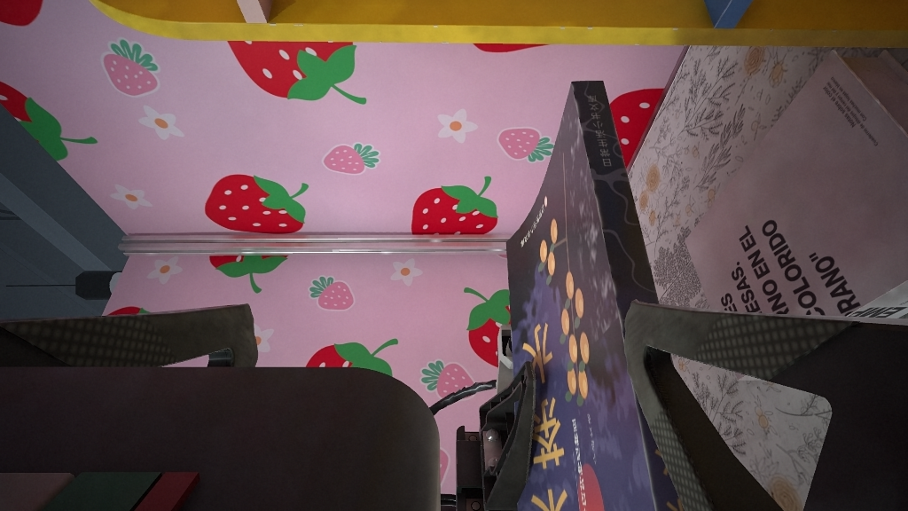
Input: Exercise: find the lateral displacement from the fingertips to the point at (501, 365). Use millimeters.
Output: Maybe 39 millimeters right.
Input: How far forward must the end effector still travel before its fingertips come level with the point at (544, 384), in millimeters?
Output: 106 millimeters forward.
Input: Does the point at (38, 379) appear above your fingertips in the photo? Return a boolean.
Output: False.
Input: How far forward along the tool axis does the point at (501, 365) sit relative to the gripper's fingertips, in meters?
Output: Looks like 0.196 meters.
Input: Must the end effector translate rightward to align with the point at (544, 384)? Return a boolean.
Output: True
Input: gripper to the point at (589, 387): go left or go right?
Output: Right for the point at (589, 387).
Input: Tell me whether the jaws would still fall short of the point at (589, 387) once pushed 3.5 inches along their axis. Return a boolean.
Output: False
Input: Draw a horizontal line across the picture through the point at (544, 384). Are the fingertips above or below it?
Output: In the picture, the fingertips are above the point at (544, 384).
